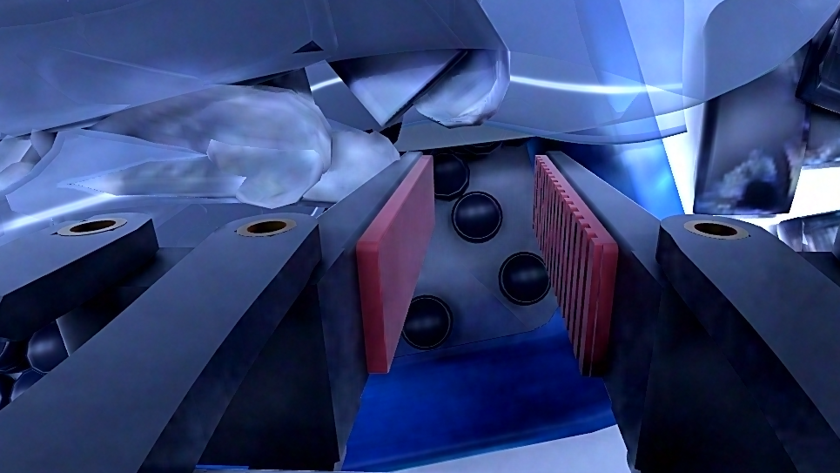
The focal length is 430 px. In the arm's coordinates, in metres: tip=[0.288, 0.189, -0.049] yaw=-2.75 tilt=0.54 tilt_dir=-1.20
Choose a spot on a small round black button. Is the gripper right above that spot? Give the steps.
Small round black button: pixel (478, 207)
Where the gripper would land: (482, 204)
Offset right in the picture ≈ -0.001 m
Offset up in the picture ≈ -0.001 m
Picture right, in the arm's axes = (cos(yaw), sin(yaw)) = (cos(-2.75), sin(-2.75)) = (-0.924, -0.382)
Picture up, in the arm's axes = (-sin(yaw), cos(yaw)) = (0.382, -0.924)
Move = offset right * picture right + offset up * picture up = -0.001 * (-0.924, -0.382) + (-0.001) * (0.382, -0.924) = (0.001, 0.001) m
Goal = tip + move = (0.288, 0.189) + (0.001, 0.001) = (0.289, 0.190) m
Distance to move = sqrt(0.001^2 + 0.001^2) = 0.001 m
Lined up (within 0.02 m)? 0.001 < 0.02, so yes
